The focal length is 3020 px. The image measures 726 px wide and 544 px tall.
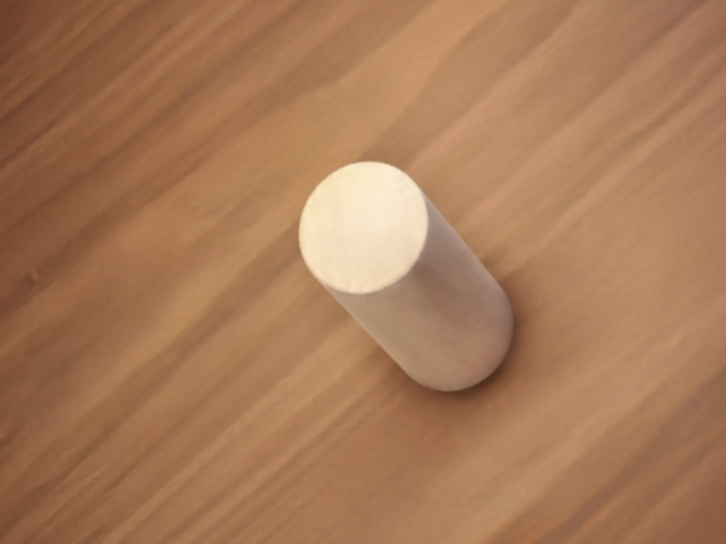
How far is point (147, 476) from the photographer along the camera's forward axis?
29.82 inches

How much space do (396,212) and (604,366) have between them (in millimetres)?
73

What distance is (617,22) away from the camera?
29.28 inches

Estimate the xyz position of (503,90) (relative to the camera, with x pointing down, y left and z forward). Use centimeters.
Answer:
(-4.5, -3.5, 75.0)

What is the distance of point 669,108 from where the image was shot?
28.89 inches

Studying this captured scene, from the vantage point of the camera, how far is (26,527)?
2.512 ft

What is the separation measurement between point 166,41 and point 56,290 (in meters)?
0.071

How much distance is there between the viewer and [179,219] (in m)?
0.772

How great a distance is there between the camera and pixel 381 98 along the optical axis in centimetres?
76.1

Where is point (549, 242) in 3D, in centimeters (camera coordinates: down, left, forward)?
(-0.7, -4.5, 73.6)

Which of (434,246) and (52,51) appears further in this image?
(52,51)

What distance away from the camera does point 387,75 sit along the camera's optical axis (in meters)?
0.762

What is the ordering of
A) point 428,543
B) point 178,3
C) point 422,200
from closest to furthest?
point 422,200, point 428,543, point 178,3

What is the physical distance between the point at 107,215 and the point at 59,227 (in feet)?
0.044

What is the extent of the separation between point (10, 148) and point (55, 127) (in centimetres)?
1.4

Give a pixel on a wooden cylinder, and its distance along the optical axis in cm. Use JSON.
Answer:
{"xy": [373, 275], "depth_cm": 68.3}

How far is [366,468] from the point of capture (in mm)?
738
